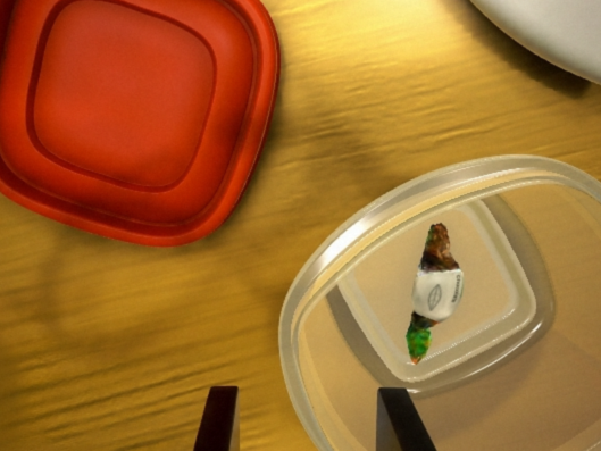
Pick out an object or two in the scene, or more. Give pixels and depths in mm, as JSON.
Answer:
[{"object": "red lid", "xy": [151, 143], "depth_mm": 221}]

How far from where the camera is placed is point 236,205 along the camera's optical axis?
0.232 metres

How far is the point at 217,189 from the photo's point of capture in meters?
0.228

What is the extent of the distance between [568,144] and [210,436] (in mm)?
189

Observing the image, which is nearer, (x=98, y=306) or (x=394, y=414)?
(x=394, y=414)

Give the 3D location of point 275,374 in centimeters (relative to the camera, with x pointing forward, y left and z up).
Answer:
(25.7, 1.1, -6.8)

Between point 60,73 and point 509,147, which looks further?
point 509,147

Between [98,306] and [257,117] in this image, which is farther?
[98,306]

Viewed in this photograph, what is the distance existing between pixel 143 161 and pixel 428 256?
0.394ft

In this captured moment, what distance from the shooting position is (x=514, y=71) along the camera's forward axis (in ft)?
0.737

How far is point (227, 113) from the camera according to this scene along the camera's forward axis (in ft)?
0.711

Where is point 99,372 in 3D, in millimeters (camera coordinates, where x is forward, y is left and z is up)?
(254, 92, -67)

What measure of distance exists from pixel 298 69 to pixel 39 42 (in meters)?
0.098

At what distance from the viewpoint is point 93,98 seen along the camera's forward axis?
215 mm

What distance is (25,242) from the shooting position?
23.7 cm

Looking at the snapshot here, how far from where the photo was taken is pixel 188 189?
8.79 inches

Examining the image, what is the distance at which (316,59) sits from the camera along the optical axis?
0.724 ft

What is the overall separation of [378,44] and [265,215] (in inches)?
3.22
